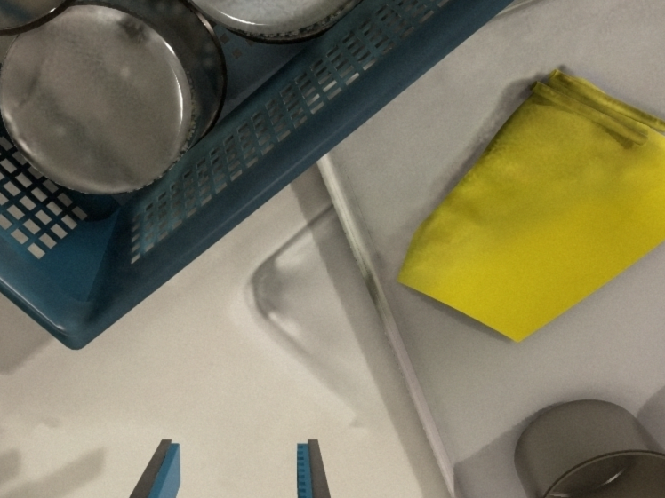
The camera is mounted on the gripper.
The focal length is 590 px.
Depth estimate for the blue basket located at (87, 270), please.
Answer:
26.6 cm
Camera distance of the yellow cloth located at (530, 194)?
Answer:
30.5 cm
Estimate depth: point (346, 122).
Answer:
21.7 cm
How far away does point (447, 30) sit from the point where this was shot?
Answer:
20.9 cm
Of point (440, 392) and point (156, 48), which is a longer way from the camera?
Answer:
point (440, 392)
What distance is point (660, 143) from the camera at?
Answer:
30.5 cm
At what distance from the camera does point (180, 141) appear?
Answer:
23.7 cm
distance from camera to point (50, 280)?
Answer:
24.8 cm
